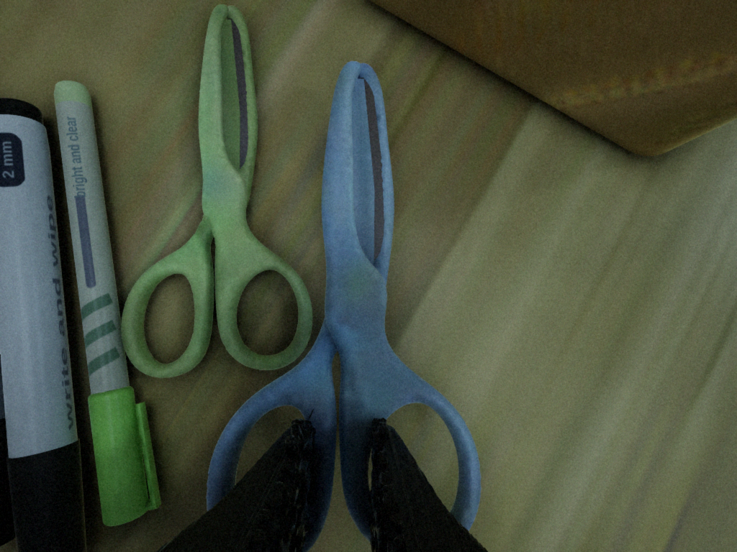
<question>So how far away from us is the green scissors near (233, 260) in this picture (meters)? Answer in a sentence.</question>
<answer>Along the camera's viewing axis, the green scissors near (233, 260) is 0.136 m out.</answer>
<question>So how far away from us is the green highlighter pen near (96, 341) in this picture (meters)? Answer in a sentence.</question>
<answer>Along the camera's viewing axis, the green highlighter pen near (96, 341) is 0.128 m out.</answer>
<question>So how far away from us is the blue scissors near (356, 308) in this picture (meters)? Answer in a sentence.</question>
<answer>Along the camera's viewing axis, the blue scissors near (356, 308) is 0.100 m out.</answer>
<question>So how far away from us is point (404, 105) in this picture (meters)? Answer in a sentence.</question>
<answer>Along the camera's viewing axis, point (404, 105) is 0.154 m out.</answer>
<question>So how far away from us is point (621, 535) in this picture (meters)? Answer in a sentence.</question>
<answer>Along the camera's viewing axis, point (621, 535) is 0.141 m out.</answer>
